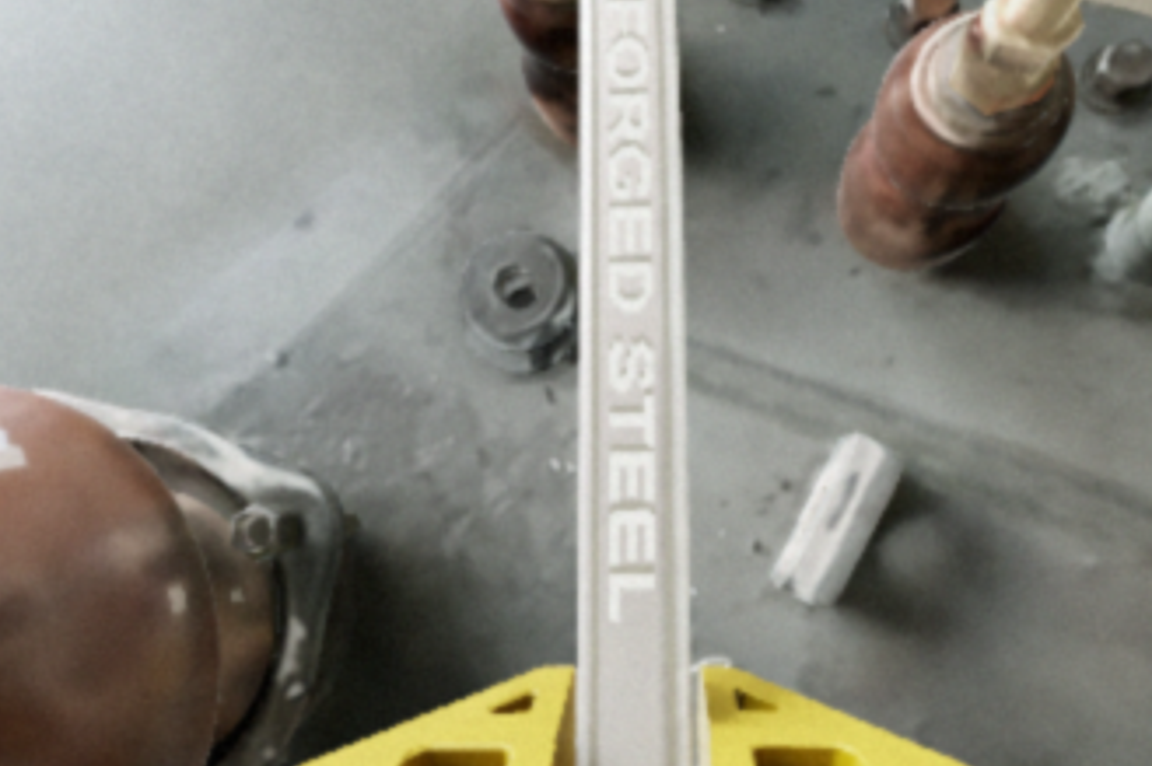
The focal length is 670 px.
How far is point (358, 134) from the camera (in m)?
0.25
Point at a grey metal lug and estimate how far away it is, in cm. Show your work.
Position in the image: (814, 571)
Opposite edges: (800, 597), (878, 440)
Size in the image = √((878 - 800)² + (597 - 440)²) = 175 px
Real size ≈ 5.1 cm
Distance = focal length · real size / size in the image = 670 · 5.1 / 175 = 19.5 cm
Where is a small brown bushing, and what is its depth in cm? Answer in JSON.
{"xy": [1013, 82], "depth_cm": 15.0}
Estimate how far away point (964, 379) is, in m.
0.22
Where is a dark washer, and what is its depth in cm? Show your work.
Position in the image: (547, 278)
Opposite edges: (519, 231), (519, 352)
Size in the image = 352 - 231 = 121 px
Real size ≈ 4.3 cm
Distance = focal length · real size / size in the image = 670 · 4.3 / 121 = 23.8 cm
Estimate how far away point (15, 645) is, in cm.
12.8
